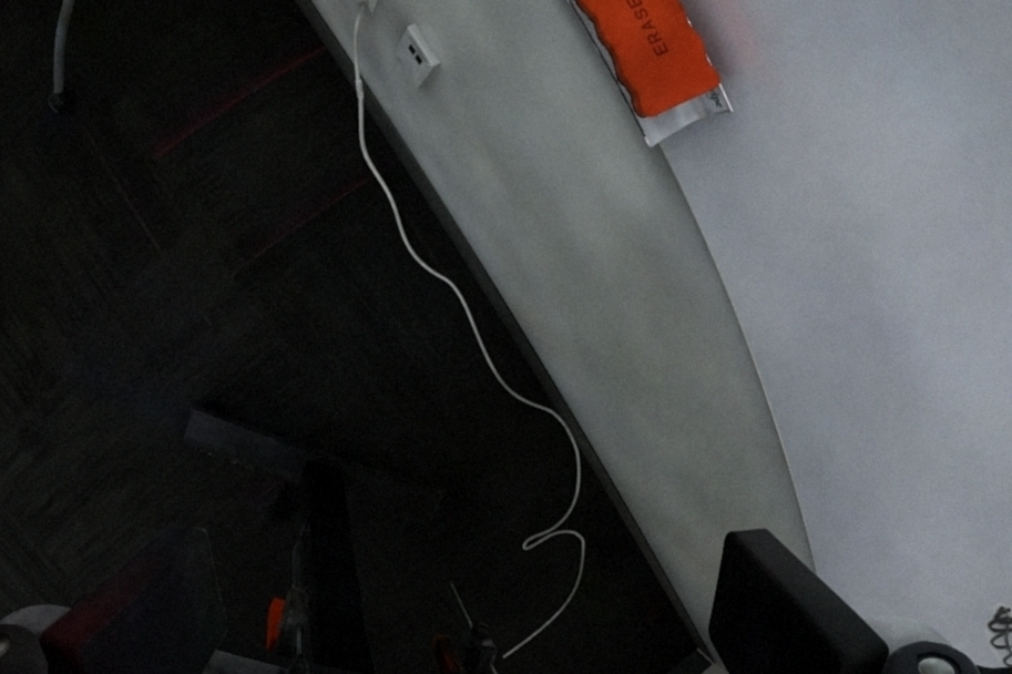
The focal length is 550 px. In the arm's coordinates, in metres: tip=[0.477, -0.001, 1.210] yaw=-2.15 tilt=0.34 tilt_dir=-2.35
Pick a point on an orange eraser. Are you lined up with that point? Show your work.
Orange eraser: pixel (668, 68)
Going straight down, the gripper lands at: (319, 278)
Error right in the image ≈ 0.173 m
Error up in the image ≈ 0.166 m
Image right, in the arm's axes = (cos(yaw), sin(yaw)) = (cos(-2.15), sin(-2.15)) = (-0.547, -0.837)
Image up, in the arm's axes = (-sin(yaw), cos(yaw)) = (0.837, -0.547)
Move = error right * image right + error up * image up = 0.173 * (-0.547, -0.837) + 0.166 * (0.837, -0.547) = (0.044, -0.236) m
Target = tip + move = (0.477, -0.001) + (0.044, -0.236) = (0.521, -0.237) m
Length of the move = sqrt(0.044^2 + (-0.236)^2) = 0.240 m
Lined up (within 0.02 m)? 0.240 >= 0.02, so no
